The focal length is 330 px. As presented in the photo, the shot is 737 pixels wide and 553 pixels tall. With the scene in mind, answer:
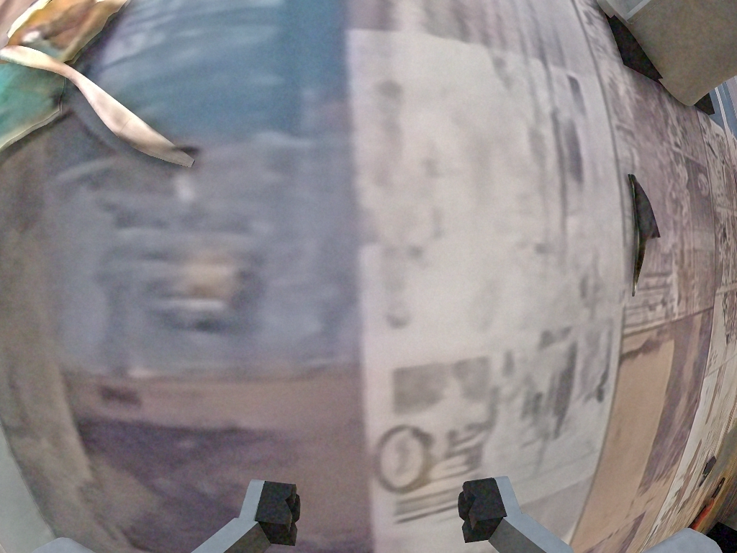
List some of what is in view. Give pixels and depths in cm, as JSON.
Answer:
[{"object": "dark angular scrap", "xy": [644, 220], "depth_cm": 16.7}]

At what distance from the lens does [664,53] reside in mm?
144

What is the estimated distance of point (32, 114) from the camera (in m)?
0.102

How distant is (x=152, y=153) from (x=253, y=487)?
5.60 inches

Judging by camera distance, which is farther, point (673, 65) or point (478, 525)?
point (673, 65)

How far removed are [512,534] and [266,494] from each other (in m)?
0.076

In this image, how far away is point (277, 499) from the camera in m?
0.083

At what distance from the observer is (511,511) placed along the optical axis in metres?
0.075

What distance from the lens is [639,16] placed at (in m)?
0.137

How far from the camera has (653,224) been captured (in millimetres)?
170

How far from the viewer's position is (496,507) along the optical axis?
0.078 metres

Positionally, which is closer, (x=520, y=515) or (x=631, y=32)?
(x=520, y=515)

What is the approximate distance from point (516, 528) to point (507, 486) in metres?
0.016

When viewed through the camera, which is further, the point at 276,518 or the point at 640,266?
the point at 640,266

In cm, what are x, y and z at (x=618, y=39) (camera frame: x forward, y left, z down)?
(15.9, -19.6, -18.5)

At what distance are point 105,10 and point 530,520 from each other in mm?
308

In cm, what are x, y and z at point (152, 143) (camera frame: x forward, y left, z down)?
(12.1, 9.8, -6.0)

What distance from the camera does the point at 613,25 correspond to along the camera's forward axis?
0.518 ft
